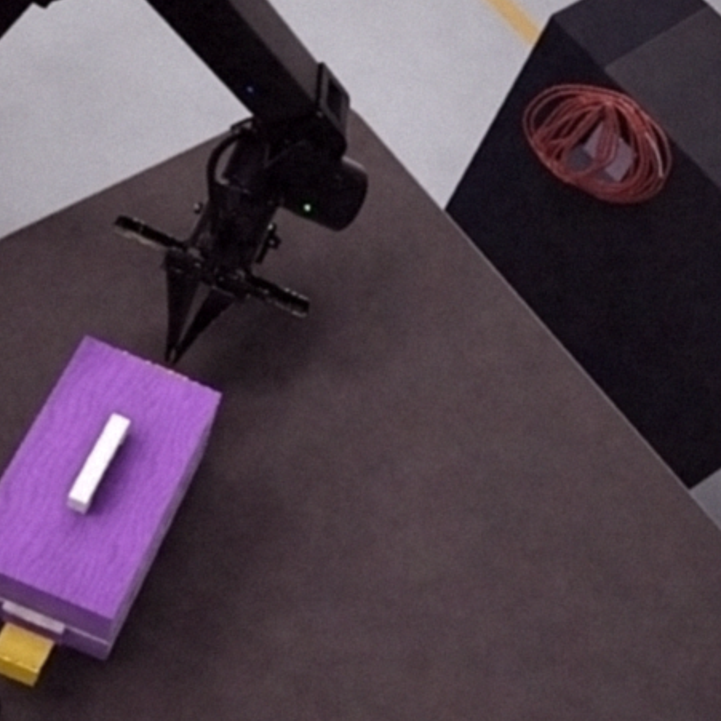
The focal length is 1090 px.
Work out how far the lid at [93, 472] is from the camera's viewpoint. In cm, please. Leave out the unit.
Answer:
74.5
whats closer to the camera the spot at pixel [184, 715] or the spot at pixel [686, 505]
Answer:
spot at pixel [184, 715]
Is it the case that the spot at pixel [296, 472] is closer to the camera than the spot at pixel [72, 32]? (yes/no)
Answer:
Yes.
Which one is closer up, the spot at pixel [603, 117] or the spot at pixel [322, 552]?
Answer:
spot at pixel [322, 552]
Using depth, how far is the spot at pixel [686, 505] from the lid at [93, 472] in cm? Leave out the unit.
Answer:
56.0
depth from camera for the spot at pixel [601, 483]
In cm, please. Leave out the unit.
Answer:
101.2
